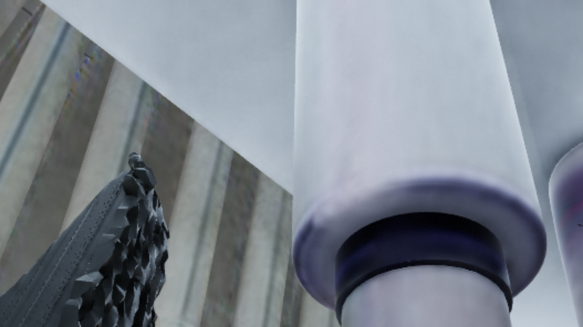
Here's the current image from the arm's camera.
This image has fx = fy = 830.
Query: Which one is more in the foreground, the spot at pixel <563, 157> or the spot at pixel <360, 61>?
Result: the spot at pixel <360, 61>
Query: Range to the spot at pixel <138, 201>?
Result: 10.3 cm
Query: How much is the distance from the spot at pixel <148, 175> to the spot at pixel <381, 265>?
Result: 3.2 cm
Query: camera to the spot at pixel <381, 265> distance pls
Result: 10.6 cm
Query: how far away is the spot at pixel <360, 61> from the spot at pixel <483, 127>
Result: 2.2 cm
